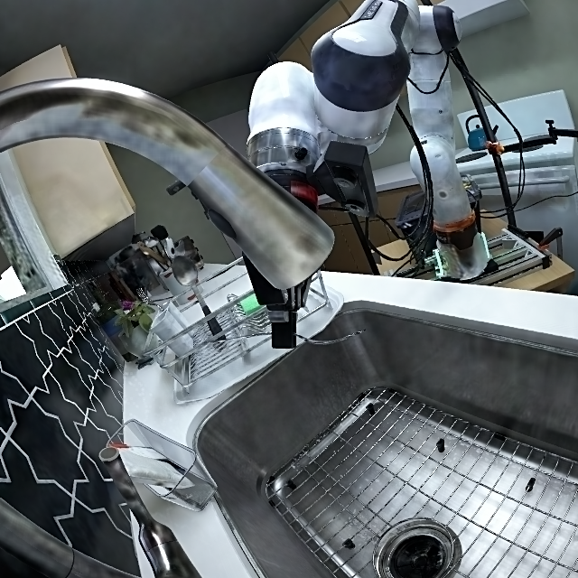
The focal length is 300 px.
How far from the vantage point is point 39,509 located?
0.156 m

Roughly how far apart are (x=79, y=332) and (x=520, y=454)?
39.47 inches

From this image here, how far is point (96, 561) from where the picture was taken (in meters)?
0.099

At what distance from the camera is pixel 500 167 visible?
2.537 ft

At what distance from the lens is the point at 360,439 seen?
1.831 ft

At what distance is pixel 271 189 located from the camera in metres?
0.129

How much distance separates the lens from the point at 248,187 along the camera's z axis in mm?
123

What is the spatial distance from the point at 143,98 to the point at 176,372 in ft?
2.079

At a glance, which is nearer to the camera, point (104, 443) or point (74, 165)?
point (104, 443)

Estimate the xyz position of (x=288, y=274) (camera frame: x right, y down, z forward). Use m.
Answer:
(0.000, -0.007, 0.141)

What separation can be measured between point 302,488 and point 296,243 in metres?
0.563

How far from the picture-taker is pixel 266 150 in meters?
0.285

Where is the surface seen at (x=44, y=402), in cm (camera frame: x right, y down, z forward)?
(-35.1, 16.3, 30.3)

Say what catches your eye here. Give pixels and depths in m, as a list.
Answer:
- curved faucet spout (274, 233): 0.131 m
- metal dish rack (213, 314): 0.493 m
- sink caddy (197, 477): 0.280 m
- plant (141, 323): 0.771 m
- wire grid (292, 485): 0.506 m

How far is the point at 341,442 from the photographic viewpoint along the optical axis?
0.572 metres

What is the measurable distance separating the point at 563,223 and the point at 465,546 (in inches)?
49.64

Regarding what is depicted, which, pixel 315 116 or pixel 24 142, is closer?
pixel 24 142

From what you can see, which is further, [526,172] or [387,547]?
[526,172]
